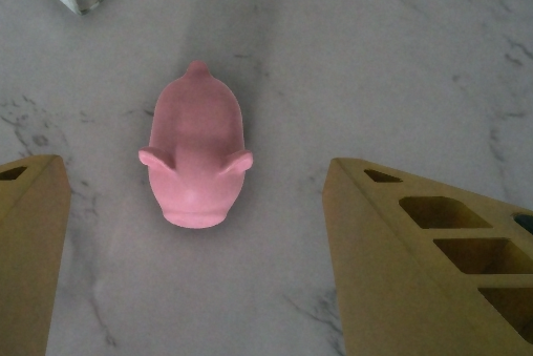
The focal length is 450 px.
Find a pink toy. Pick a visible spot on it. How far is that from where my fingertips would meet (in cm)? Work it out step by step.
Where the fingertips would meet: at (199, 172), depth: about 10.1 cm
Pink toy: at (189, 119), depth: about 13.3 cm
Ahead = object depth - fingertip depth = 13.3 - 10.1 = 3.2 cm
Right of the fingertips: about -0.3 cm
Down from the fingertips: about -1.4 cm
Straight-line distance = sqrt(ahead^2 + right^2 + down^2) = sqrt(3.2^2 + (-0.3)^2 + (-1.4)^2) = 3.5 cm
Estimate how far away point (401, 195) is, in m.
0.08
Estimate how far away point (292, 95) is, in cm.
16.6
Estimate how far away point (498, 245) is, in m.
0.07
